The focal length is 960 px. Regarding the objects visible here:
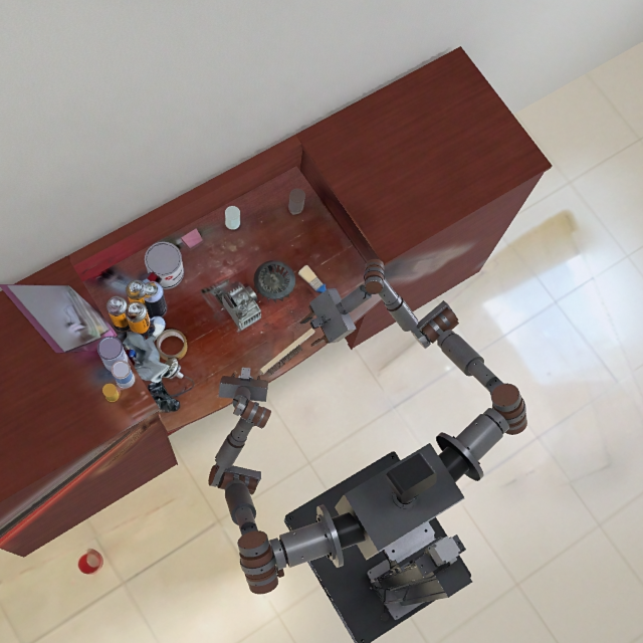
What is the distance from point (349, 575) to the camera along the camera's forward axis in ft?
11.016

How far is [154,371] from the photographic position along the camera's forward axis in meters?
2.975

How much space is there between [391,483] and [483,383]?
534mm

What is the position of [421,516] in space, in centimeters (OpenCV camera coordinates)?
(27.3, 53.3, 262.0)

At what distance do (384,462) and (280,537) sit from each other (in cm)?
91.6

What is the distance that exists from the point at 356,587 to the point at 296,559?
802mm

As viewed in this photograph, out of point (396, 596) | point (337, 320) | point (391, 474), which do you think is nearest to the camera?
point (391, 474)

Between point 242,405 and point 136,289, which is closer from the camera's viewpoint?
point 242,405

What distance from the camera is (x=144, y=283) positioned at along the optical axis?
9.701 ft

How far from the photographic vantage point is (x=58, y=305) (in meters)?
2.918

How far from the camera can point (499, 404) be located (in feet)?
9.082

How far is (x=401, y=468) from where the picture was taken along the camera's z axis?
244.5cm

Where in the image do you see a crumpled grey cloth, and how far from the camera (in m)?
(151, 365), 2.982 m

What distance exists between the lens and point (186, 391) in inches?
117.46

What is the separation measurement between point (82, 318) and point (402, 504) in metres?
1.112

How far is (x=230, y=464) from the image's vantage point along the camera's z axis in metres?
2.862

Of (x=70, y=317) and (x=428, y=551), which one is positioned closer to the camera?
(x=428, y=551)

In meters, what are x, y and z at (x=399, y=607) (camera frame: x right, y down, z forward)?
(0.270, 0.990, 3.323)

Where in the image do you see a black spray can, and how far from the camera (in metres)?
[156, 292], 2.943 metres
